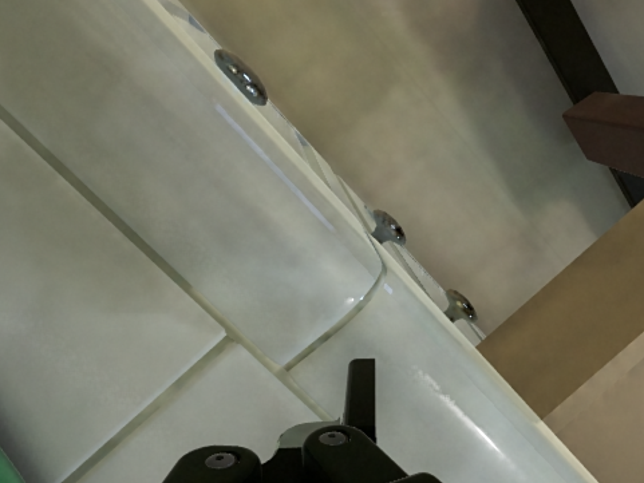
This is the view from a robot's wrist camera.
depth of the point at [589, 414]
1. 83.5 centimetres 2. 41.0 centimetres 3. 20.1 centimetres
2.
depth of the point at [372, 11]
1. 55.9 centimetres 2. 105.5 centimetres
2.
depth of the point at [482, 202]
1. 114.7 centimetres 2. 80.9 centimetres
1.
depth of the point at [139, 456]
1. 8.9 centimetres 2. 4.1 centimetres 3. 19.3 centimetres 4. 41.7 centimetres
3.
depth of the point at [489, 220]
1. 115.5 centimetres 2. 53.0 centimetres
1.
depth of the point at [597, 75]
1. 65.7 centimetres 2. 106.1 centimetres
2.
